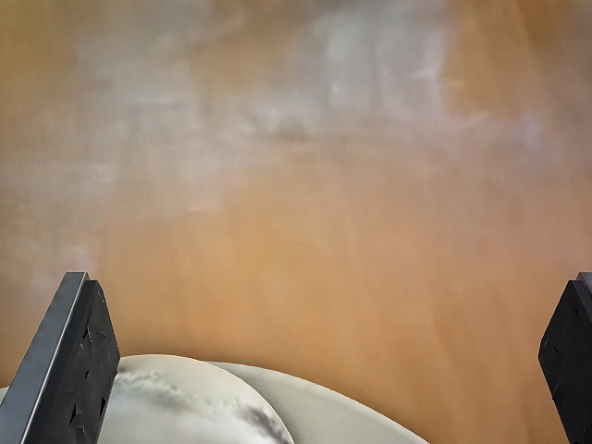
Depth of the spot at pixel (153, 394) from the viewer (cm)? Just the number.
16.9
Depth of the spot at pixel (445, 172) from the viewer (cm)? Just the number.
20.8
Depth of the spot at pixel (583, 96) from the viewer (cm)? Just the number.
21.0
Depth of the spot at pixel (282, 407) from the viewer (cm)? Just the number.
19.5
